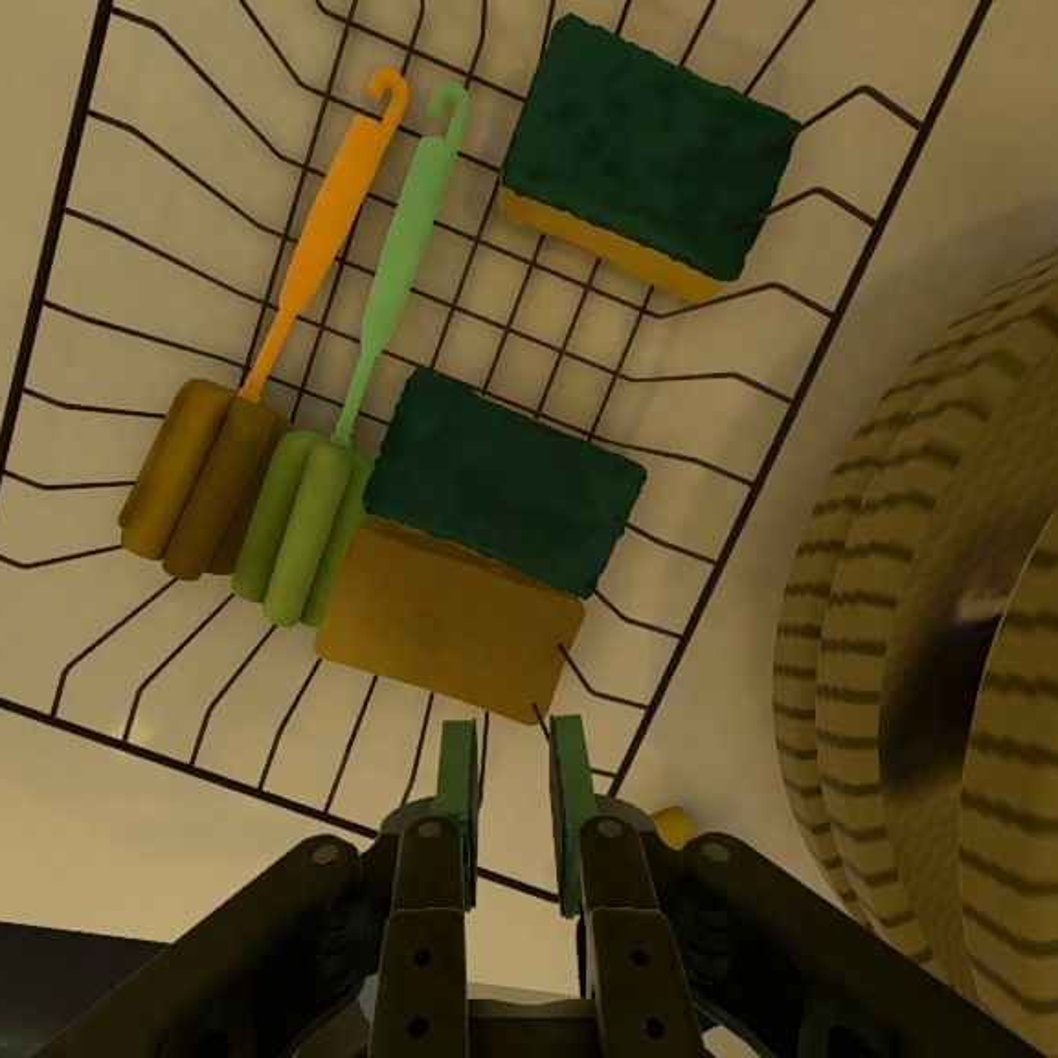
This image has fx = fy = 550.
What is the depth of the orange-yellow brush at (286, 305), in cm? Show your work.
True span ≈ 23.4 cm
Opposite edges: (163, 571), (396, 71)
Apparent span = √((396 - 163)² + (571 - 71)²) = 552 px
Depth = focal length · true span / apparent span = 550 · 23.4 / 552 = 23.3 cm
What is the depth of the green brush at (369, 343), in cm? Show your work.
True span ≈ 23.6 cm
Opposite edges: (276, 624), (457, 82)
Apparent span = √((457 - 276)² + (624 - 82)²) = 571 px
Depth = focal length · true span / apparent span = 550 · 23.6 / 571 = 22.7 cm
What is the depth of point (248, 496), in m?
0.247
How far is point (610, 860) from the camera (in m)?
0.097
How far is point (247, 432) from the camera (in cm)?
22.8
